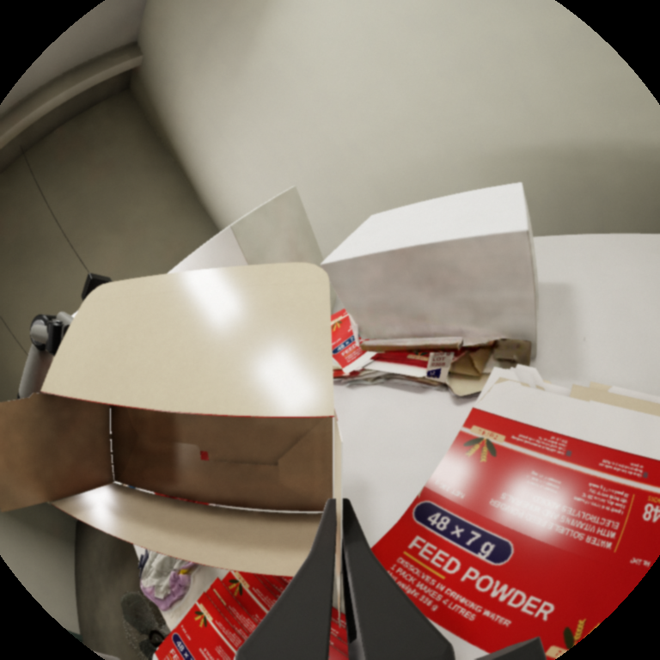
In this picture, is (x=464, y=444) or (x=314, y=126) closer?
(x=464, y=444)

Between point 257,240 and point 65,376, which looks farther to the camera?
point 257,240

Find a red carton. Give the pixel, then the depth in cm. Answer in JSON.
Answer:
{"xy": [226, 597], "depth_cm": 22.9}

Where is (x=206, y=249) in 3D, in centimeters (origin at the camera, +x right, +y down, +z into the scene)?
(-23.3, -15.2, 47.0)

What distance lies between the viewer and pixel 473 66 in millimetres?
538

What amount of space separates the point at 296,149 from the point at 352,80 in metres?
0.591

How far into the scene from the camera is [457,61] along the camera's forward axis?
55.6 cm

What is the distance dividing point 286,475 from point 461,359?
285 mm

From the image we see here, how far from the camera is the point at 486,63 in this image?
499 mm

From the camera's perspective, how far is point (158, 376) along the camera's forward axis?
140mm

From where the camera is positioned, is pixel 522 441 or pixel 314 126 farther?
pixel 314 126

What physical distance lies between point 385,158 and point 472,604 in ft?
4.605

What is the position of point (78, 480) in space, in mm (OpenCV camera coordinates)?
(-228, 137, 147)

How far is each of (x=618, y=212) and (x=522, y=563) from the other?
114.1cm

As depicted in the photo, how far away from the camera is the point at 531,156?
659 millimetres

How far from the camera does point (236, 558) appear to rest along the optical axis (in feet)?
0.393

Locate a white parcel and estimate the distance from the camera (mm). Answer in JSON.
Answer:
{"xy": [444, 252], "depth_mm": 307}

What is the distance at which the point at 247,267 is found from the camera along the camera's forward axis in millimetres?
196

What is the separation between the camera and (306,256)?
24.44 inches
